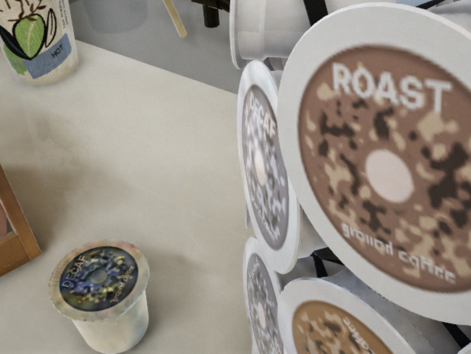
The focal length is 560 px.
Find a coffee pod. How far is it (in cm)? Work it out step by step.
Pixel: (94, 302)
Edges: (99, 239), (99, 351)
Span in pixels = 351 − 239 = 112 px
Real span ≈ 5.9 cm
Distance = focal length × real span ÷ span in pixels = 560 × 5.9 ÷ 112 = 29.5 cm
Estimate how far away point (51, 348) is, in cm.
30.6
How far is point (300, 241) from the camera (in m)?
0.115
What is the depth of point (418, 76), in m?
0.073
